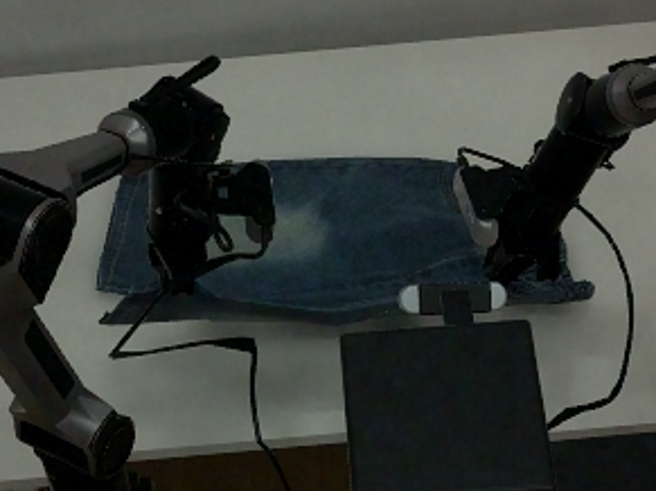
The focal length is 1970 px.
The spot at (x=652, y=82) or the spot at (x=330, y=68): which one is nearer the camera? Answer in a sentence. The spot at (x=652, y=82) is nearer.
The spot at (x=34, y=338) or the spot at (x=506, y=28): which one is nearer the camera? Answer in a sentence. The spot at (x=34, y=338) is nearer.
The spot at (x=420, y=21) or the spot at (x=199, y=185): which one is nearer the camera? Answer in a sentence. The spot at (x=199, y=185) is nearer.
